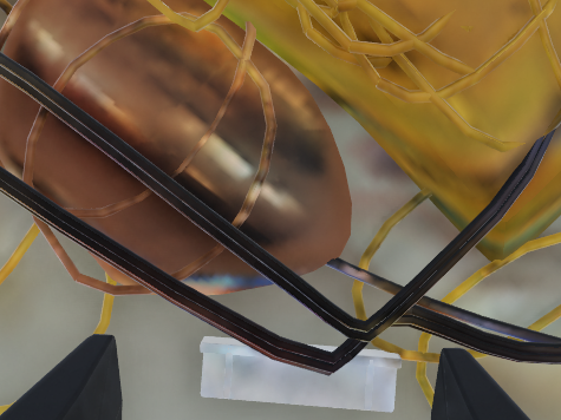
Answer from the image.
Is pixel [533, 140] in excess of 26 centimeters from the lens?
No.
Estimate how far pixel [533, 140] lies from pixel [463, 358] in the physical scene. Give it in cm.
3.1 centimeters.
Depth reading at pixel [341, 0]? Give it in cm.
10.9 centimeters.
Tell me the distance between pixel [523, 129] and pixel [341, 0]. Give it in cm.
2.9 centimeters.
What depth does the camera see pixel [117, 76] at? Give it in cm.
12.0 centimeters.
